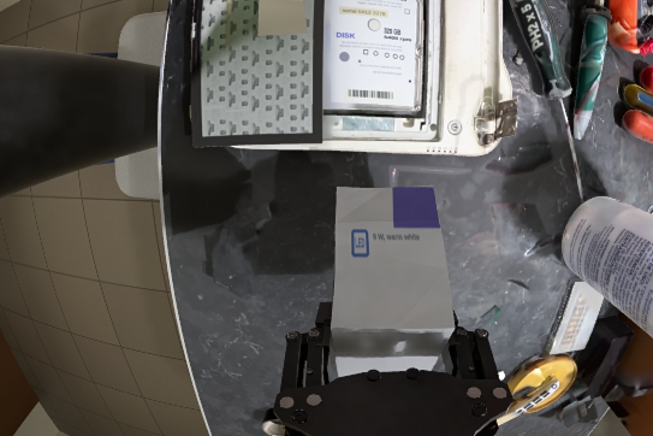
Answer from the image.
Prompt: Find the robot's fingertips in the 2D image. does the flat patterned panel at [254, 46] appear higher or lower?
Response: In the 2D image, the flat patterned panel at [254, 46] appears higher than the robot's fingertips.

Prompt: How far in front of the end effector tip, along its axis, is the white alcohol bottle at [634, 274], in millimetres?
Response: Close to 12 millimetres.

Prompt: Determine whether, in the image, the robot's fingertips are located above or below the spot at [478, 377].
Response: In the image, the robot's fingertips are above the spot at [478, 377].

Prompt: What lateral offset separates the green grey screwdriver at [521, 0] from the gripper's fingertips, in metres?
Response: Looks like 0.107 metres right.

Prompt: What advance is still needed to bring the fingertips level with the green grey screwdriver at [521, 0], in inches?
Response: Approx. 3.8 inches.

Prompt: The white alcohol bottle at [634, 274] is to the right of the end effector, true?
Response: Yes

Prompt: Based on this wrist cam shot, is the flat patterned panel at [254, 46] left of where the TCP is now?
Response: Yes

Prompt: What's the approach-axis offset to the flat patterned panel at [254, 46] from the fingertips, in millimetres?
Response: About 77 millimetres along the axis.

